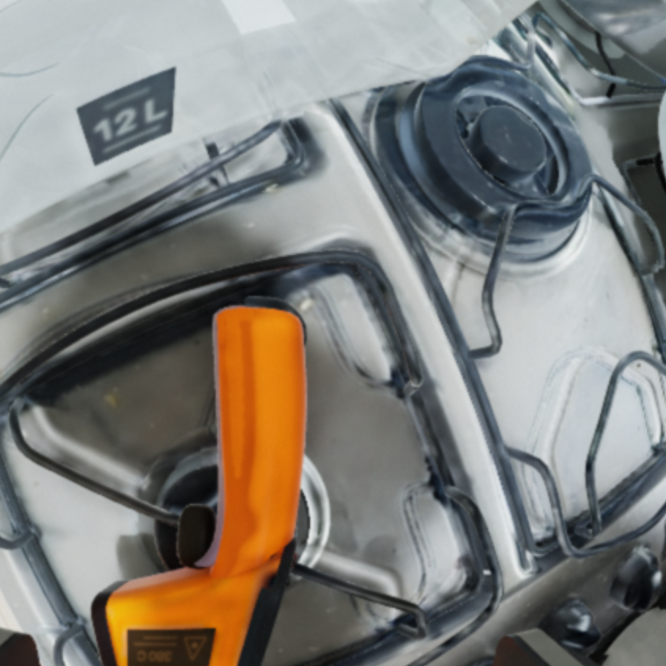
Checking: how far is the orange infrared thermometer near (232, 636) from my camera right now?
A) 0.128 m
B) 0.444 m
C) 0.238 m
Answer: A
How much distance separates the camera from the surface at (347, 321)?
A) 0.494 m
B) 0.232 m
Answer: B
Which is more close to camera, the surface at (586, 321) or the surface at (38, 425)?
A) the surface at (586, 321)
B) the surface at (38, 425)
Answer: B
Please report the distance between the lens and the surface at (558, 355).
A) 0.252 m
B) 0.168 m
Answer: A
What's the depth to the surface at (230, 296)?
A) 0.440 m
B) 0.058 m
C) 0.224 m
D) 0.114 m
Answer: C
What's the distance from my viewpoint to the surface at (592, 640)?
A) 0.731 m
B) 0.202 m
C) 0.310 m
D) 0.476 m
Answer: B
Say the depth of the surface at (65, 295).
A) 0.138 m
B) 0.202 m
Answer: B
